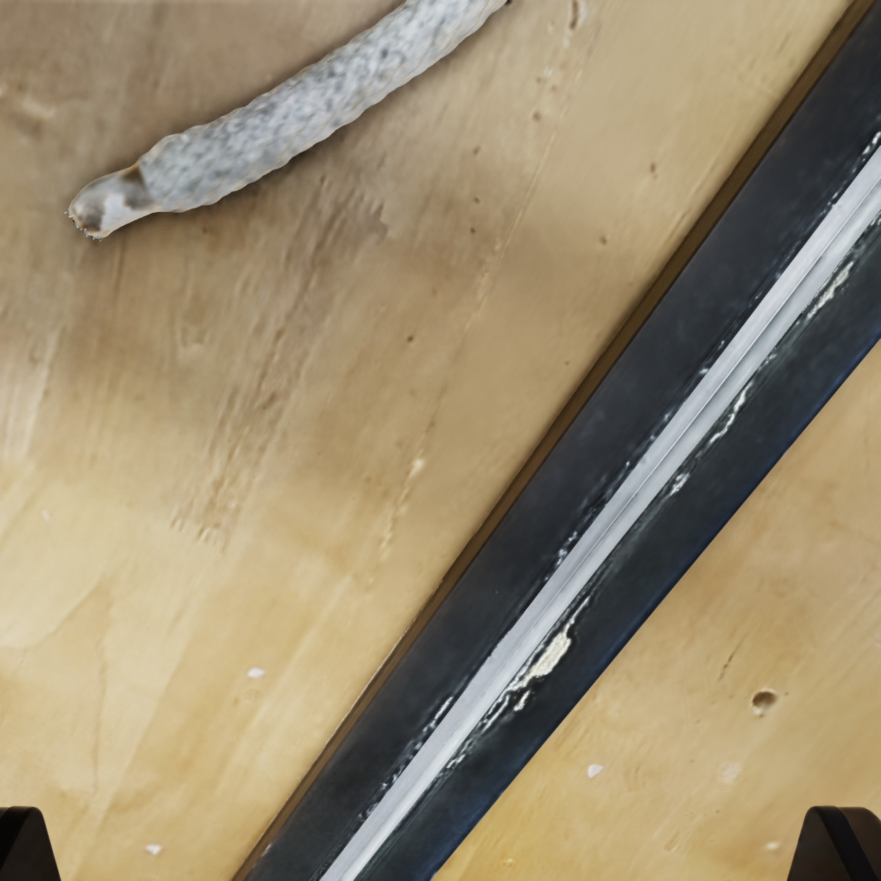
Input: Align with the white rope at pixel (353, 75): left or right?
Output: left
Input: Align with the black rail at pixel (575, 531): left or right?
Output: right
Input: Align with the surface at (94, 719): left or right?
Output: left
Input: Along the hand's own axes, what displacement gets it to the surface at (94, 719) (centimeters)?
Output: 13 cm left, 17 cm down, 17 cm forward
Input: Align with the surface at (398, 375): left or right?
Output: left
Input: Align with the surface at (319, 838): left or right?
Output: left
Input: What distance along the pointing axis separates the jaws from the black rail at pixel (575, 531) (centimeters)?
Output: 17 cm
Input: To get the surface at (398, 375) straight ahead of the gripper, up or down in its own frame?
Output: down
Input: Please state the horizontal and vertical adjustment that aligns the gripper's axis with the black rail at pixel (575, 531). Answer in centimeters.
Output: 5 cm right, 8 cm down
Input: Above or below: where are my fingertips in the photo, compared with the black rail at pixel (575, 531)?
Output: below
